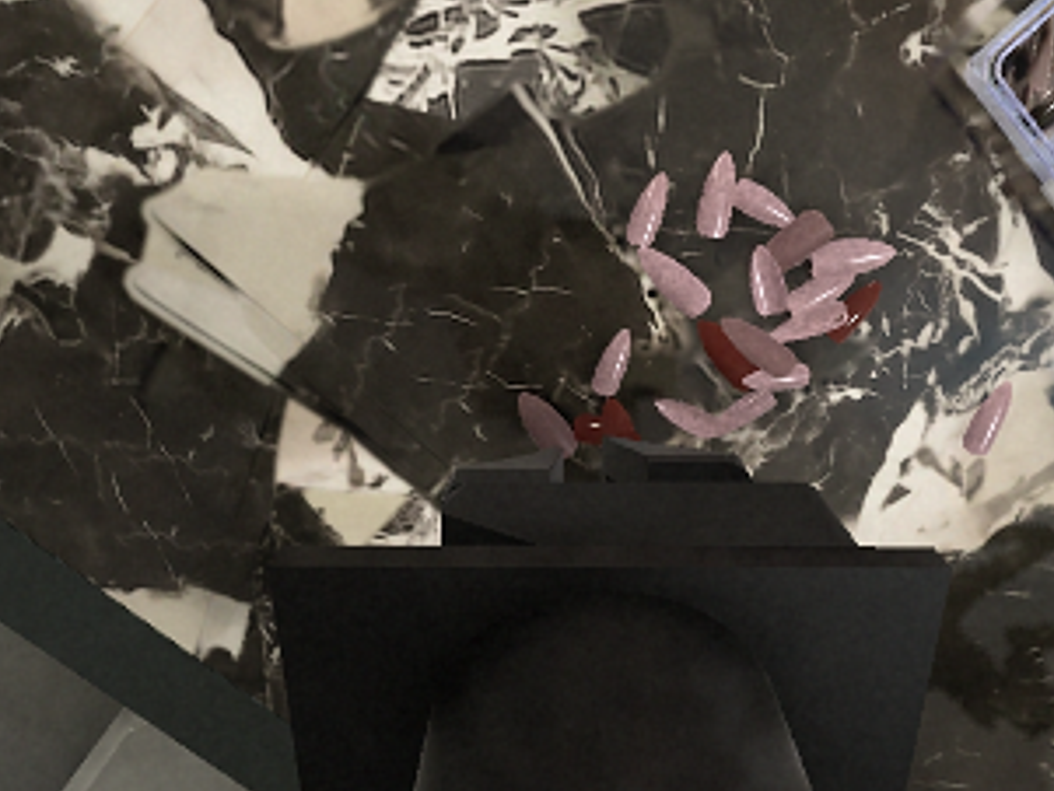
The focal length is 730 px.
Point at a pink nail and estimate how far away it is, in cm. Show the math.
Location: (688, 299)
Opposite edges: (642, 248), (703, 309)
Size in pixels = sqrt((703 - 642)**2 + (309 - 248)**2) = 86 px
Actual size ~ 2.5 cm
Distance = focal length * actual size / size in pixels = 730 * 2.5 / 86 = 21.2 cm
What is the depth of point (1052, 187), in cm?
19.6
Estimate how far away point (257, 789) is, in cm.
28.0
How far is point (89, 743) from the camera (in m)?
0.494
